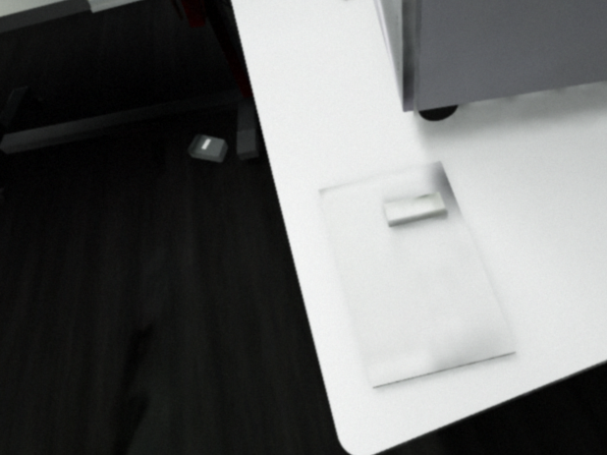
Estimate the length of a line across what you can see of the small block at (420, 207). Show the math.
Physical size ≈ 6.0 cm
Endpoints: (385, 216), (443, 202)
Size in pixels = √((443 − 385)² + (216 − 202)²) = 60 px
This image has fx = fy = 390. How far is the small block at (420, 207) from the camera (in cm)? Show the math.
Depth = focal length × physical size / size in pixels = 390 × 6.0 / 60 = 39.0 cm
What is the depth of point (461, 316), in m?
0.335
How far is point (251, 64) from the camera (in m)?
0.587
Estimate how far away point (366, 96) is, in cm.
52.0
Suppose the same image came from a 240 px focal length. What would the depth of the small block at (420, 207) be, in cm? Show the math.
Depth = focal length × physical size / size in pixels = 240 × 6.0 / 60 = 24.0 cm
